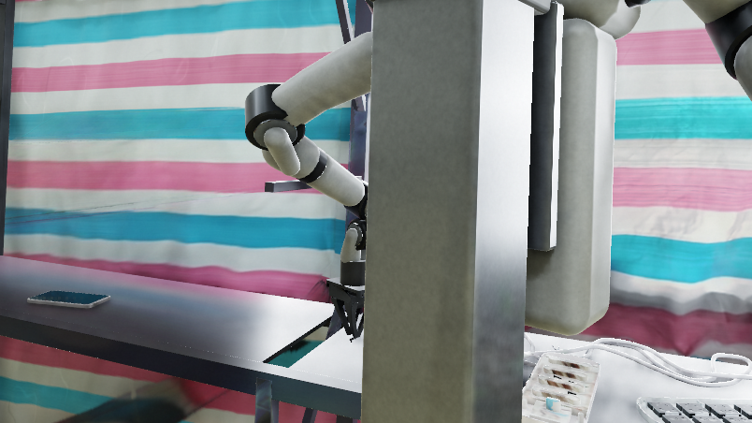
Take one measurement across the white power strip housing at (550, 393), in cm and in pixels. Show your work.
Physical span ~ 9.6 cm
Edge pixels: (524, 386), (591, 404)
Span in the image = sqrt((591 - 524)**2 + (404 - 386)**2) = 69 px
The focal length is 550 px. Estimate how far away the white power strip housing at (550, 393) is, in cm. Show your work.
Distance from the camera = focal length * physical span / span in the image = 550 * 9.6 / 69 = 76.5 cm
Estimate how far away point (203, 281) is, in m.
1.432
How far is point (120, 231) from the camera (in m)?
1.531
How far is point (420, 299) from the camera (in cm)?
42.4
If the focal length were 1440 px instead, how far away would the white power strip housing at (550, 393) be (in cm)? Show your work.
Distance from the camera = focal length * physical span / span in the image = 1440 * 9.6 / 69 = 200.3 cm
